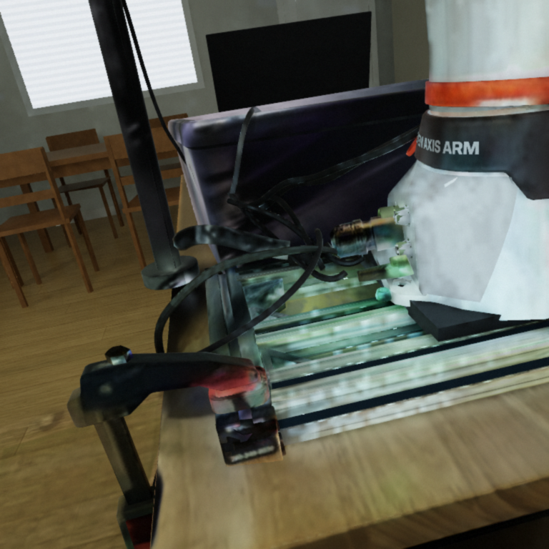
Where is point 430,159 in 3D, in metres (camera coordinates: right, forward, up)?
(0.114, 0.324, 0.084)

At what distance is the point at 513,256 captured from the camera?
306mm

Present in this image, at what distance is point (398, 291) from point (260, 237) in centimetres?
13.4

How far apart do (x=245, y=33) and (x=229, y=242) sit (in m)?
0.648

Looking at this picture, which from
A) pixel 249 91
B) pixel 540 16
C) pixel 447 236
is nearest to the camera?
pixel 540 16

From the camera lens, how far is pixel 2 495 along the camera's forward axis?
4.244 feet

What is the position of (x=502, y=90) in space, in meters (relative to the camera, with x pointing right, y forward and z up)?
(0.139, 0.272, 0.112)

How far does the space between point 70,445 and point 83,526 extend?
0.350 meters

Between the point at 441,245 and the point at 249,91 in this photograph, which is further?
the point at 249,91

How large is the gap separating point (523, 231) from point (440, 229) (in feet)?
0.173

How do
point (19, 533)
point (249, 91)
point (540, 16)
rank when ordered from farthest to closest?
point (19, 533)
point (249, 91)
point (540, 16)

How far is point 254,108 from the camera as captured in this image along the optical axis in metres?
0.448

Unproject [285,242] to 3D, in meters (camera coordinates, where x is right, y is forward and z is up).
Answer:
(0.010, 0.416, 0.030)

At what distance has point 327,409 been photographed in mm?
293

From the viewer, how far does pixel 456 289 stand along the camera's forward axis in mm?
331

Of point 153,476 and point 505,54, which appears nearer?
point 505,54

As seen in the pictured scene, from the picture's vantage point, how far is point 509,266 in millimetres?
309

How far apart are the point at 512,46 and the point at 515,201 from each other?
9.4cm

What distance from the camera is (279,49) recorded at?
910 millimetres

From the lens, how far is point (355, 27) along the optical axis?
91.4 centimetres

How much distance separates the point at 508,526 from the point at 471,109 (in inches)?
10.07

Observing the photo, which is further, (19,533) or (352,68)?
(19,533)

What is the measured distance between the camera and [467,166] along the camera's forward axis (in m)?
0.298
